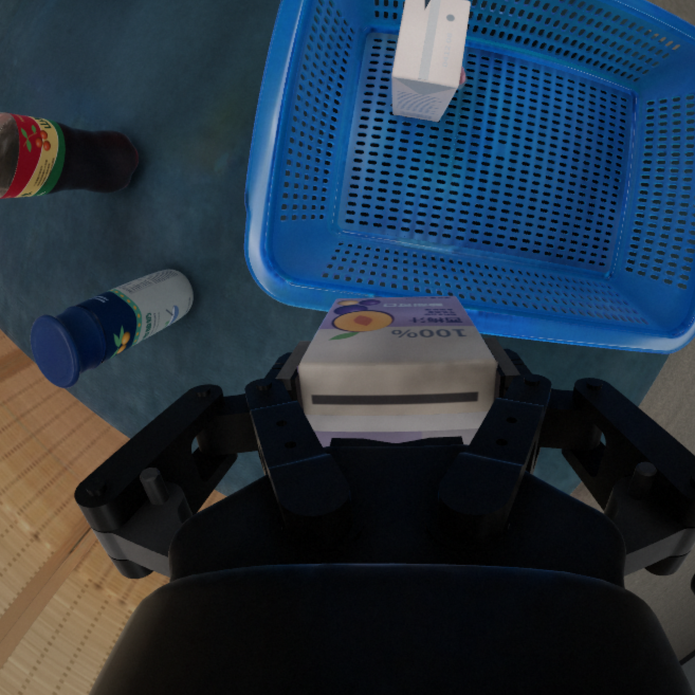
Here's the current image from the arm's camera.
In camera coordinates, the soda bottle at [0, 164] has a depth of 16 centimetres.
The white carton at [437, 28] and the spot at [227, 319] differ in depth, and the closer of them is the white carton at [437, 28].
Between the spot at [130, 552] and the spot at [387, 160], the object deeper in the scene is the spot at [387, 160].
